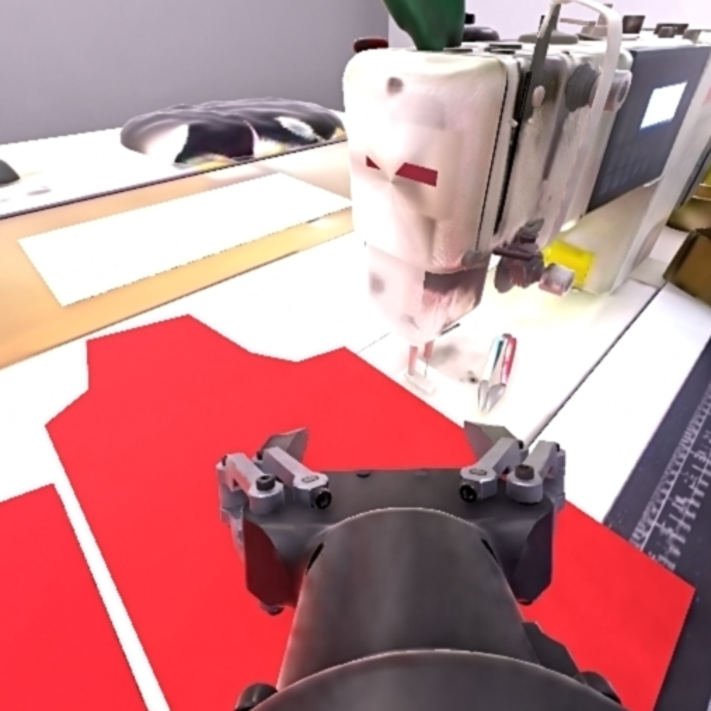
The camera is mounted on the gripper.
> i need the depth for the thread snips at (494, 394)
Roughly 31.1 cm.
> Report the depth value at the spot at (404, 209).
Roughly 19.4 cm.
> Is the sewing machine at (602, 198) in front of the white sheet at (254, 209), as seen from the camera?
Yep.
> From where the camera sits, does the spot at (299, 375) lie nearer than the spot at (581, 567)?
Nope.
